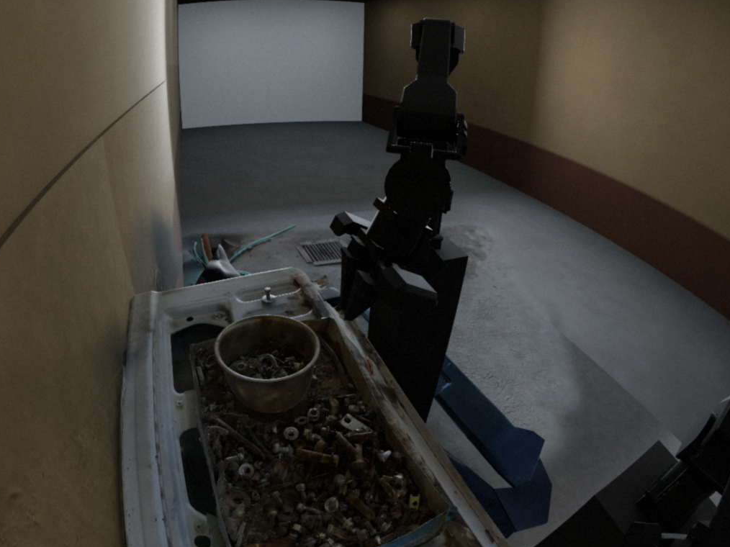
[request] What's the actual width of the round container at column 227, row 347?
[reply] 5 inches
